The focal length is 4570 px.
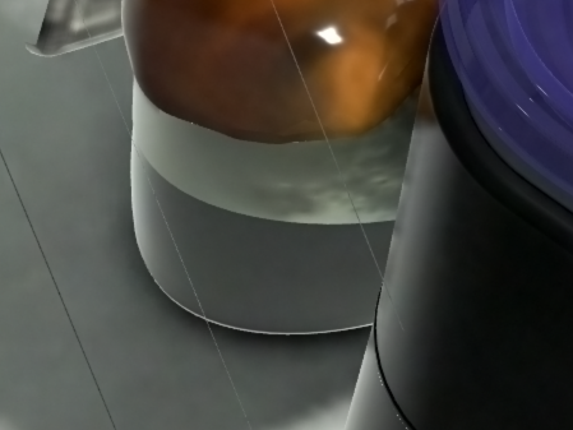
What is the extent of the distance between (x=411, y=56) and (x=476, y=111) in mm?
40

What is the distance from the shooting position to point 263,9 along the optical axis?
835 mm

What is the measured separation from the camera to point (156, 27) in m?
0.841

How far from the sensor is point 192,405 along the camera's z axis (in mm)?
1065

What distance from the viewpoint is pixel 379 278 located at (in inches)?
41.81

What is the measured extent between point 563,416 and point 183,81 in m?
0.092

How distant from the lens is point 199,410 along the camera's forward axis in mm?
1064

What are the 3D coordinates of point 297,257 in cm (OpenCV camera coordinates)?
(0.3, 1.0, 104.7)

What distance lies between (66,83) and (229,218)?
0.305ft

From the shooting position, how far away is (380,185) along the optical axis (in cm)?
102.6

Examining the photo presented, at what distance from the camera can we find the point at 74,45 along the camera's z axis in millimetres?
950

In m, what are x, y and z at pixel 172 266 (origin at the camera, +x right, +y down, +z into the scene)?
(-0.026, 0.012, 1.066)

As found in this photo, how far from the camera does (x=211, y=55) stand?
2.732 ft

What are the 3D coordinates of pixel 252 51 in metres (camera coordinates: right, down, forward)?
(-0.006, -0.030, 0.832)

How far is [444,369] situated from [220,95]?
0.065 meters

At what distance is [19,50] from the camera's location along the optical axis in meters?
1.120
